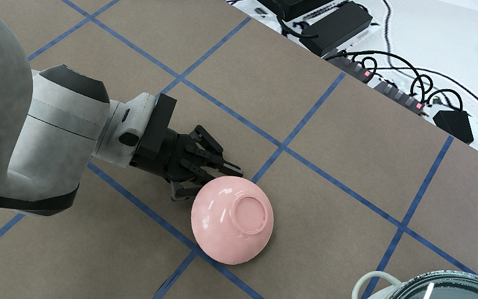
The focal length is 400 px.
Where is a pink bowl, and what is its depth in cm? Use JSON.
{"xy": [229, 221], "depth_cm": 55.7}
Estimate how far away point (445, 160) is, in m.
0.751
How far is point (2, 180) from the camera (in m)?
0.339
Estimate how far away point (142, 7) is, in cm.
87.0
